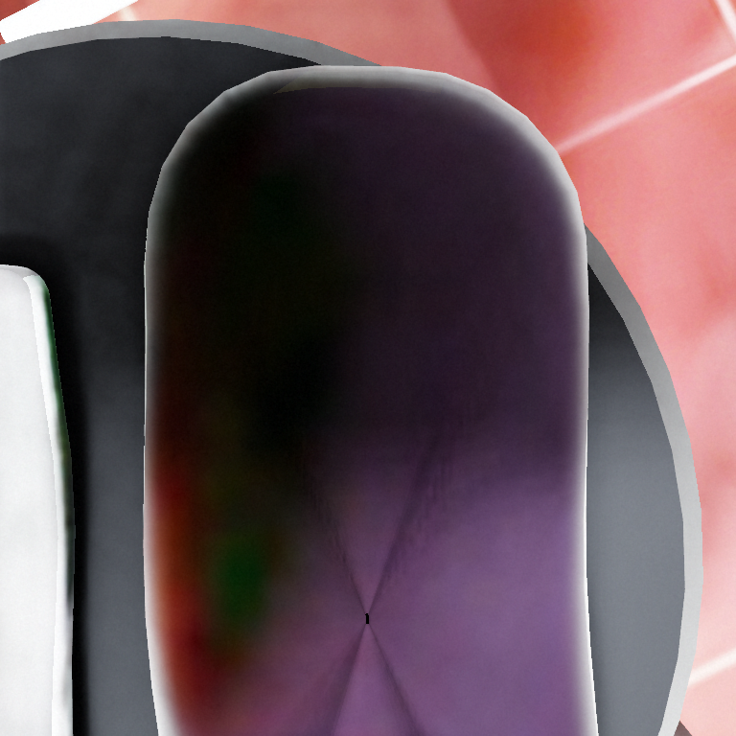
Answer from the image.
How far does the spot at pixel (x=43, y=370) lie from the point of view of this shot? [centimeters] The range from the camera to the spot at pixel (x=43, y=370) is 17.5 centimeters.
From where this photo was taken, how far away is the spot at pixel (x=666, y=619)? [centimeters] The depth of the spot at pixel (x=666, y=619) is 19.0 centimeters.
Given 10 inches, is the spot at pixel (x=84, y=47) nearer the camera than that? Yep
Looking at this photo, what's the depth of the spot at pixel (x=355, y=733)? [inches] The range from the camera to the spot at pixel (x=355, y=733) is 6.0 inches.
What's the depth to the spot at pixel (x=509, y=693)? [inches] From the lens, the spot at pixel (x=509, y=693) is about 5.9 inches away.
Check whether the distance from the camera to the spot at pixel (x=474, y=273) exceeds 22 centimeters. Nope
